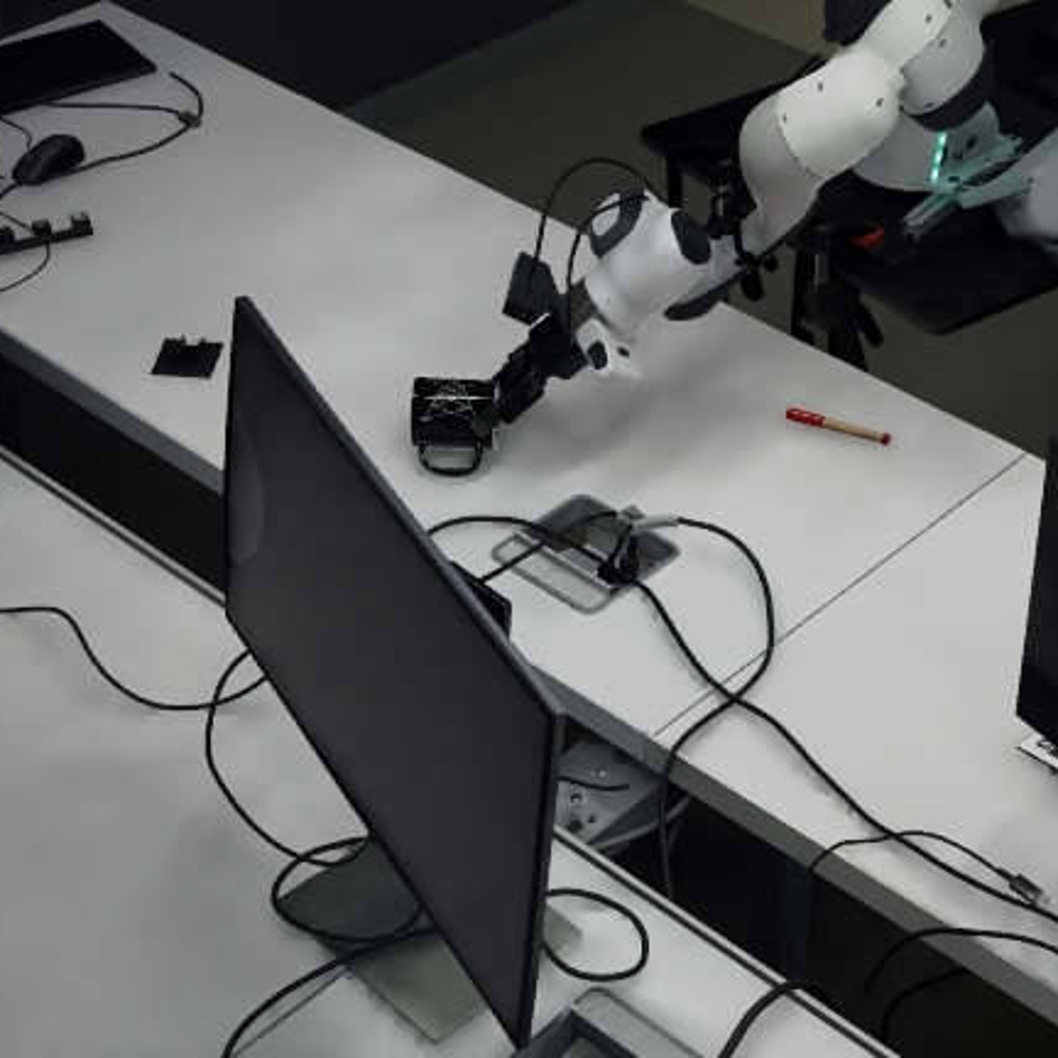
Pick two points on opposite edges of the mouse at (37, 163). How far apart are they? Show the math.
Actual span ≈ 10.9 cm
Opposite edges: (12, 178), (80, 141)
Apparent span = √((80 - 12)² + (178 - 141)²) = 77 px
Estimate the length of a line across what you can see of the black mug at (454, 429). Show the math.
Actual span ≈ 11.5 cm
Opposite edges: (454, 380), (454, 477)
Apparent span = 477 - 380 = 97 px
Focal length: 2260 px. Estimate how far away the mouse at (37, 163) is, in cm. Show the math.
Depth = focal length · actual span / apparent span = 2260 · 10.9 / 77 = 319.9 cm
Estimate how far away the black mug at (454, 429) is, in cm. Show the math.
Depth = focal length · actual span / apparent span = 2260 · 11.5 / 97 = 267.9 cm
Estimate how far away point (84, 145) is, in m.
3.198
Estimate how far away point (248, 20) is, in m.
4.346
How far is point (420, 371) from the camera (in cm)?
279.3
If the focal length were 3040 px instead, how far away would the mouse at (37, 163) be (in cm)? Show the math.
Depth = focal length · actual span / apparent span = 3040 · 10.9 / 77 = 430.3 cm
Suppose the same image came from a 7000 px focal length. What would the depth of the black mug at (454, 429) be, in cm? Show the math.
Depth = focal length · actual span / apparent span = 7000 · 11.5 / 97 = 829.9 cm
